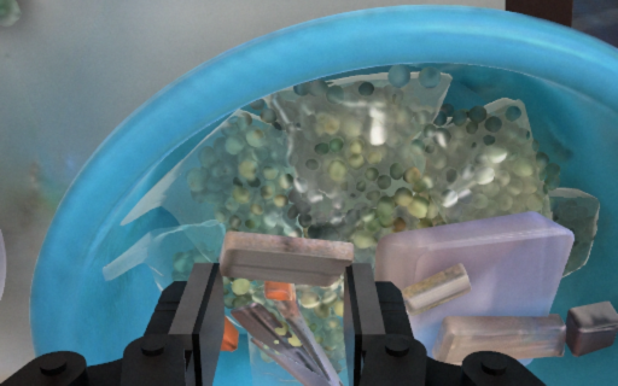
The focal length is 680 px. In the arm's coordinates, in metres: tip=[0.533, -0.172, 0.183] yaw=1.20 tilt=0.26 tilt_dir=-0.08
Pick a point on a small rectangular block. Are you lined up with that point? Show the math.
Small rectangular block: pixel (419, 300)
Where the gripper would land: (271, 136)
Offset right in the image ≈ 0.051 m
Offset up in the image ≈ -0.052 m
Image right, in the arm's axes = (cos(yaw), sin(yaw)) = (cos(1.20), sin(1.20)) = (0.362, 0.932)
Image up, in the arm's axes = (-sin(yaw), cos(yaw)) = (-0.932, 0.362)
Move = offset right × image right + offset up × image up = 0.051 × (0.362, 0.932) + (-0.052) × (-0.932, 0.362) = (0.067, 0.029) m
Target = tip + move = (0.533, -0.172) + (0.067, 0.029) = (0.600, -0.143) m
Distance to move = √(0.067² + 0.029²) = 0.073 m
Lined up (within 0.02 m)? 0.073 ≥ 0.02, so no
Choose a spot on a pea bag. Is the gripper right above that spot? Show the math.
Pea bag: pixel (248, 192)
Where the gripper would land: (271, 136)
Offset right in the image ≈ -0.010 m
Offset up in the image ≈ -0.020 m
Image right, in the arm's axes = (cos(yaw), sin(yaw)) = (cos(1.20), sin(1.20)) = (0.362, 0.932)
Image up, in the arm's axes = (-sin(yaw), cos(yaw)) = (-0.932, 0.362)
Move = offset right × image right + offset up × image up = -0.010 × (0.362, 0.932) + (-0.020) × (-0.932, 0.362) = (0.015, -0.017) m
Target = tip + move = (0.533, -0.172) + (0.015, -0.017) = (0.548, -0.189) m
Distance to move = √(0.015² + (-0.017)²) = 0.023 m
Lined up (within 0.02 m)? 0.023 ≥ 0.02, so no
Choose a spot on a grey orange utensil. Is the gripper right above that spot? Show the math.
Grey orange utensil: pixel (318, 368)
Where the gripper would land: (271, 136)
Offset right in the image ≈ 0.015 m
Offset up in the image ≈ -0.105 m
Image right, in the arm's axes = (cos(yaw), sin(yaw)) = (cos(1.20), sin(1.20)) = (0.362, 0.932)
Image up, in the arm's axes = (-sin(yaw), cos(yaw)) = (-0.932, 0.362)
Move = offset right × image right + offset up × image up = 0.015 × (0.362, 0.932) + (-0.105) × (-0.932, 0.362) = (0.103, -0.024) m
Target = tip + move = (0.533, -0.172) + (0.103, -0.024) = (0.636, -0.196) m
Distance to move = √(0.103² + (-0.024)²) = 0.106 m
Lined up (within 0.02 m)? 0.106 ≥ 0.02, so no
